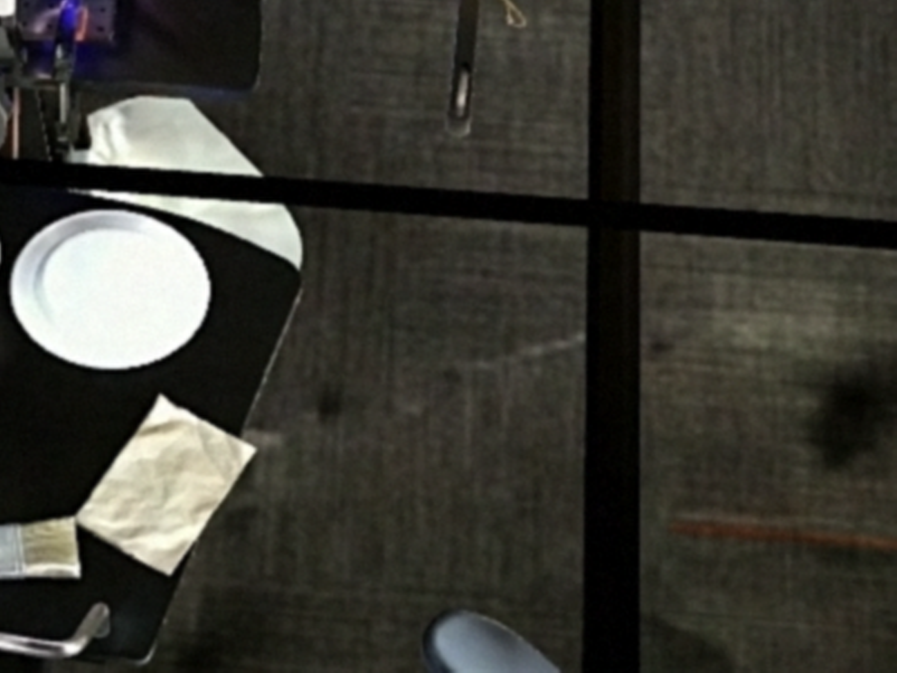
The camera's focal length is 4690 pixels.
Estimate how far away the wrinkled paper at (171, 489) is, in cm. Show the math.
Physical size ≈ 10.7 cm
Edge pixels: (118, 454), (210, 516)
Apparent size = sqrt((210 - 118)^2 + (516 - 454)^2) = 111 px
Depth = focal length * physical size / apparent size = 4690 * 10.7 / 111 = 452.1 cm
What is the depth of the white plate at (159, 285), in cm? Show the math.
Physical size ≈ 19.3 cm
Edge pixels: (11, 289), (210, 289)
Apparent size = 210 - 11 = 199 px
Depth = focal length * physical size / apparent size = 4690 * 19.3 / 199 = 454.9 cm
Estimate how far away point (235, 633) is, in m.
5.133
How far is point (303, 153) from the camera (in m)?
5.560
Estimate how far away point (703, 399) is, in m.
5.341
